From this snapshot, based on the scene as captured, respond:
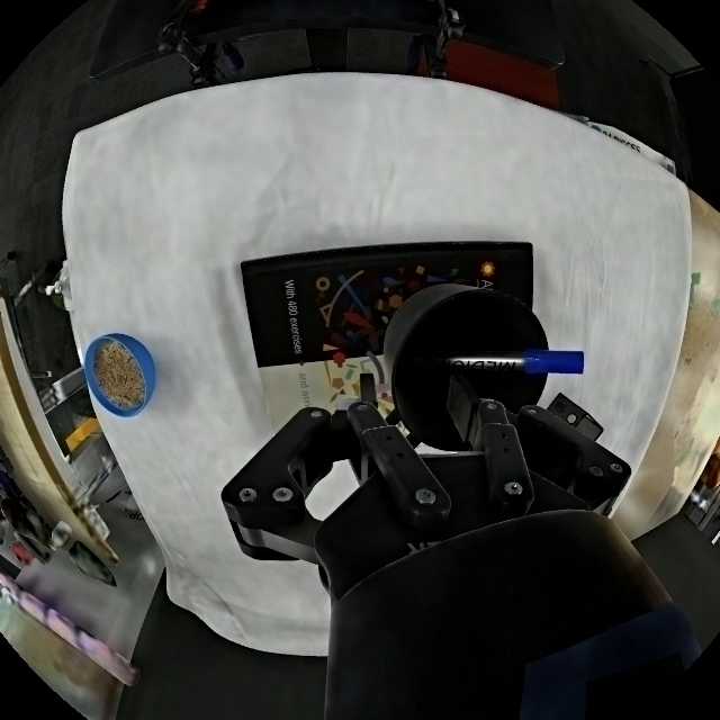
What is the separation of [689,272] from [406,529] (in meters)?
0.60

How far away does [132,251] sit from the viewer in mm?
264

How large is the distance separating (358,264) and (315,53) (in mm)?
567

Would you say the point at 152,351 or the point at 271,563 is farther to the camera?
the point at 271,563

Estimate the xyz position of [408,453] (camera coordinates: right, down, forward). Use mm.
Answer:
(15, 28, 89)

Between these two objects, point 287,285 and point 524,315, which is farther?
point 287,285

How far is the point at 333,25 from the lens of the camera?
0.19 m

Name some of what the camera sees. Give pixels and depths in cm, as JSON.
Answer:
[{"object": "marker pen", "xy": [421, 357], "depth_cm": 25.7}, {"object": "blue bowl", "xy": [132, 377], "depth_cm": 28.2}]

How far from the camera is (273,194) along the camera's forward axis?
0.26 meters

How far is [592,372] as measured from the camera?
13.81 inches

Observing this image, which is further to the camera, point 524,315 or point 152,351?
point 152,351

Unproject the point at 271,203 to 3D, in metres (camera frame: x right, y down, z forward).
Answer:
(-0.084, -0.149, 0.262)

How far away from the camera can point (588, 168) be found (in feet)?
0.83

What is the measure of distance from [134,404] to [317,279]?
258mm

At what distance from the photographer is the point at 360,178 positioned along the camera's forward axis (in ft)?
0.84

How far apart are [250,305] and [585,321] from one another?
0.39m

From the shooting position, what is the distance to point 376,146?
0.794 feet

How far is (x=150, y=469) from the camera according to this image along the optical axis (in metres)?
0.36
